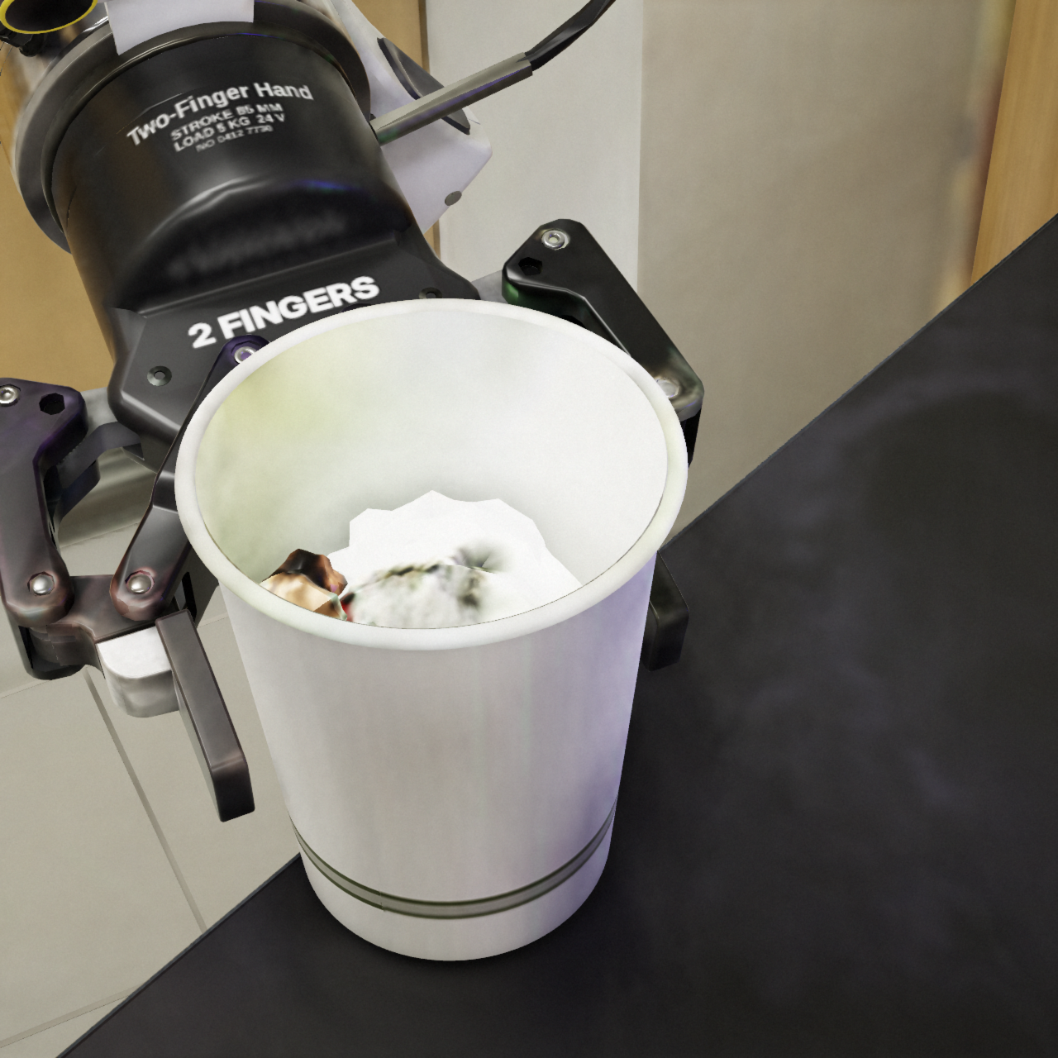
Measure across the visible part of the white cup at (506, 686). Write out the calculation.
Actual span ~ 12.4 cm
Edge pixels: (370, 305), (583, 901)
Span in the image = sqrt((583 - 370)**2 + (901 - 305)**2) = 633 px
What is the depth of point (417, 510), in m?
0.382
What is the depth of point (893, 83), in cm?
119.2
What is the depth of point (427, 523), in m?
0.376
